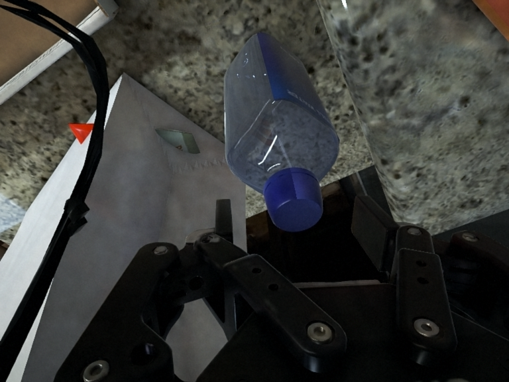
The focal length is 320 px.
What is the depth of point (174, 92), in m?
0.307
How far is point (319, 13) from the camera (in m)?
0.271
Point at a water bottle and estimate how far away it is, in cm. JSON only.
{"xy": [268, 113], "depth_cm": 18.1}
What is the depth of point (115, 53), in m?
0.280
